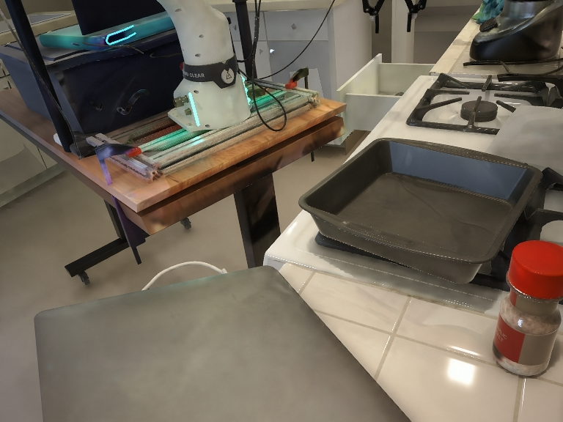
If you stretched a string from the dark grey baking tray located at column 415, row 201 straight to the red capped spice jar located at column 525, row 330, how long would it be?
About 25.4cm

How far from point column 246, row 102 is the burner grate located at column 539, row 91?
About 63.4cm

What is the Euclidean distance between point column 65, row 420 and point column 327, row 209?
About 35.3cm

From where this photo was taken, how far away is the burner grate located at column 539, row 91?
About 94.7cm

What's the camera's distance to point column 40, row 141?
About 123.1cm

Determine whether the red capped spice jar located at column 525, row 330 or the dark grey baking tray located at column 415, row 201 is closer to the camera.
The red capped spice jar

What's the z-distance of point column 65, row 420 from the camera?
About 31.7cm

